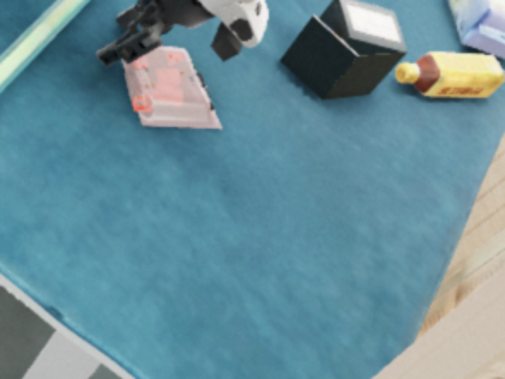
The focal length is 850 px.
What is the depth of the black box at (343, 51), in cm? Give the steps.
Actual size ≈ 16.3 cm
Edges: (310, 88), (383, 8)
Size in the image = sqrt((383 - 310)^2 + (88 - 8)^2) = 108 px
Distance = focal length * actual size / size in the image = 850 * 16.3 / 108 = 128.3 cm
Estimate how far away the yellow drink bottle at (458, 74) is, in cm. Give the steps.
Actual size ≈ 6.6 cm
Edges: (458, 95), (460, 53)
Size in the image = sqrt((460 - 458)^2 + (95 - 53)^2) = 42 px
Distance = focal length * actual size / size in the image = 850 * 6.6 / 42 = 133.6 cm
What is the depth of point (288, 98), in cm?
121.2
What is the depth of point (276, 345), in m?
0.972
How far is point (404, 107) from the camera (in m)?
1.320
